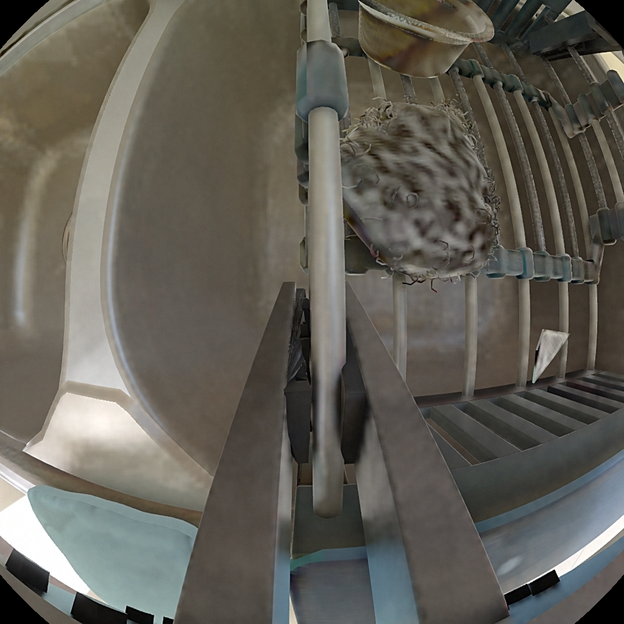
Q: Which one is more in the foreground, the steel wool ball seen at (434, 216) or the drain rack seen at (570, 453)?
A: the drain rack
Q: Which one is more in the foreground, the white scrap seen at (552, 347) or the surface at (446, 220)?
A: the surface at (446, 220)
Q: Which one is more in the foreground, the surface at (532, 345) or the surface at (428, 76)?
A: the surface at (428, 76)
Q: Which one is more in the foreground, the surface at (410, 359) or the surface at (399, 365)?
A: the surface at (399, 365)
Q: Which one is more in the foreground, the surface at (116, 352) or the surface at (234, 155)?
A: the surface at (116, 352)
